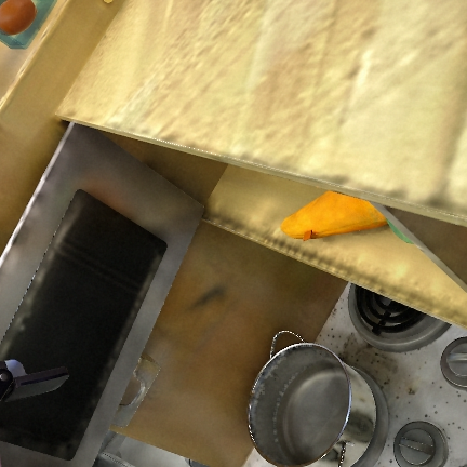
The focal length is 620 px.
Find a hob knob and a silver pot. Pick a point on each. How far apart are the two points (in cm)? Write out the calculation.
Hob knob: pixel (413, 445), depth ≈ 58.5 cm
Silver pot: pixel (302, 413), depth ≈ 68.8 cm
Difference in the image plane ≈ 8.7 cm
Depth difference = 68.8 - 58.5 = 10.3 cm
Distance = √(difference in the image plane² + depth difference²) = √(8.7² + 10.3²) = 13.5 cm
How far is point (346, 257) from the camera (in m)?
0.45
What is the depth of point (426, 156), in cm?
22.0
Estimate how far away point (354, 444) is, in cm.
58.9
